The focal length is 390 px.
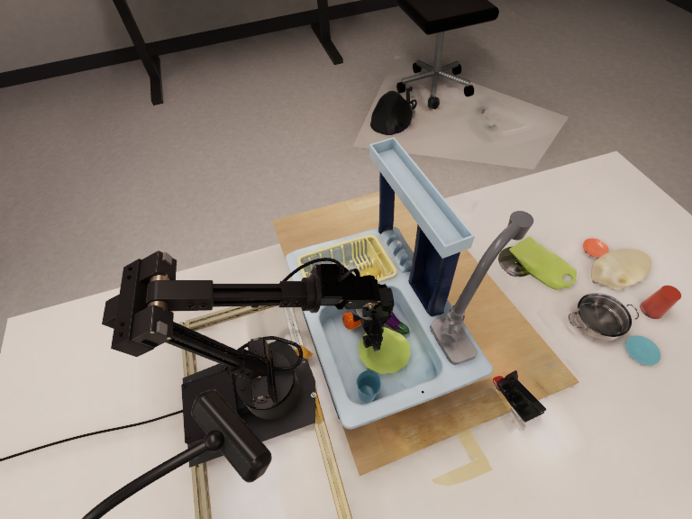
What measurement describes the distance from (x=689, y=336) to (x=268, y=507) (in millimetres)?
844

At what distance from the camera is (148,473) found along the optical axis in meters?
0.324

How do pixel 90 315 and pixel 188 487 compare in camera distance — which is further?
pixel 90 315

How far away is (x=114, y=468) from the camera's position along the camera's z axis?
684mm

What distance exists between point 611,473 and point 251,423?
60.3 cm

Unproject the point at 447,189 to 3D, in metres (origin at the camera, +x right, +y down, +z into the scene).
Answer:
(0.534, -0.368, 2.071)

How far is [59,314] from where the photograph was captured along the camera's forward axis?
875mm

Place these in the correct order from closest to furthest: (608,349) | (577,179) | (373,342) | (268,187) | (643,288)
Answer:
(373,342) → (608,349) → (643,288) → (577,179) → (268,187)

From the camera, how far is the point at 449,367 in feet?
1.987

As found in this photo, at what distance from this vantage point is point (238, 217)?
80.16 inches

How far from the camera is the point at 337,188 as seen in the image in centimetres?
212.0

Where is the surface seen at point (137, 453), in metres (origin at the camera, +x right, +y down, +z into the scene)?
(-0.370, 0.344, 0.697)

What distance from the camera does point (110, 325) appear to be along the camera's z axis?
0.430m

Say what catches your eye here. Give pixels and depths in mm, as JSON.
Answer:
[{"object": "flat green slab", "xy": [532, 257], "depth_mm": 887}, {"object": "black bag", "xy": [395, 113], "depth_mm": 2350}, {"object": "yellow dish rack", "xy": [382, 264], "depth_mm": 726}, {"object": "cream oval toy", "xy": [610, 264], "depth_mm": 856}, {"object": "blue cup", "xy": [368, 385], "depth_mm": 643}, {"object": "silver metal pot", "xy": [605, 323], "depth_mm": 791}]

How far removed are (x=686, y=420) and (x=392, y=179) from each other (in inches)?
25.98

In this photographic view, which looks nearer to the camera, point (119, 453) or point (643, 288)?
point (119, 453)

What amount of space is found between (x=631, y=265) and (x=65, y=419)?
1.189 metres

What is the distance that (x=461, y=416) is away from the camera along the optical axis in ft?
2.272
